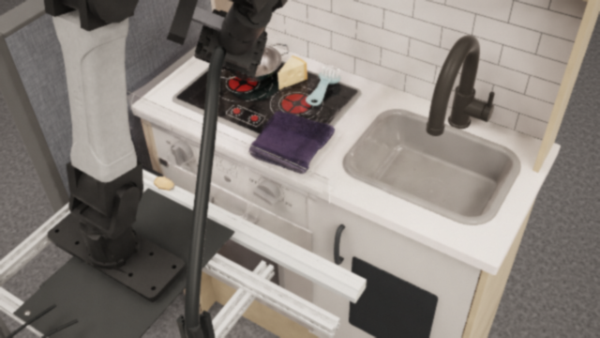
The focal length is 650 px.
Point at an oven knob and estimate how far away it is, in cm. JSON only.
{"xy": [183, 155], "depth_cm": 111.8}
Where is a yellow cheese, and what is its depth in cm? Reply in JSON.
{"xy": [293, 64], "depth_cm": 113.1}
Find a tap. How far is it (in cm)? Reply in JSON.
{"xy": [487, 115], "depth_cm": 101.8}
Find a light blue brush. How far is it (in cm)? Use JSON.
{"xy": [333, 77], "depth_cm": 113.0}
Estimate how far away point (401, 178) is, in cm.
107.4
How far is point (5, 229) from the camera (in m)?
1.771
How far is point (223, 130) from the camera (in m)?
1.072
